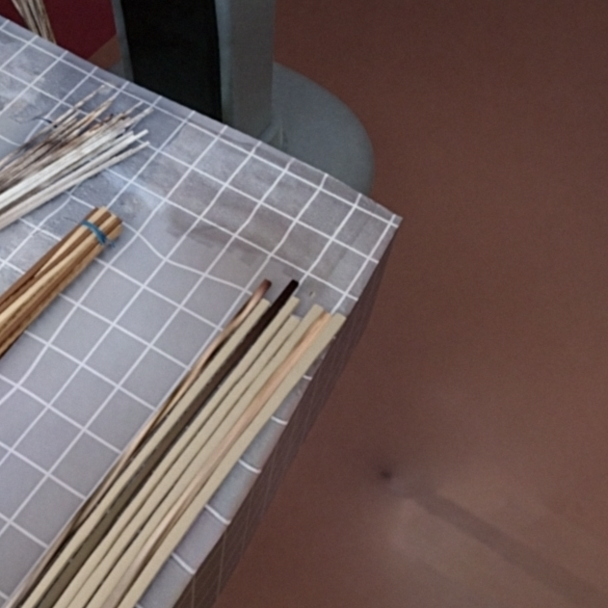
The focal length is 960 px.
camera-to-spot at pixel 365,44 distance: 2.2 metres
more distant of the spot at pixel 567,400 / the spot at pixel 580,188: The spot at pixel 580,188
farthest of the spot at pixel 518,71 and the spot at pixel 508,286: The spot at pixel 518,71
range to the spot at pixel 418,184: 2.0 metres
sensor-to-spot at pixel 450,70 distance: 2.2 metres
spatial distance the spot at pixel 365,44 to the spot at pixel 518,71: 0.4 metres
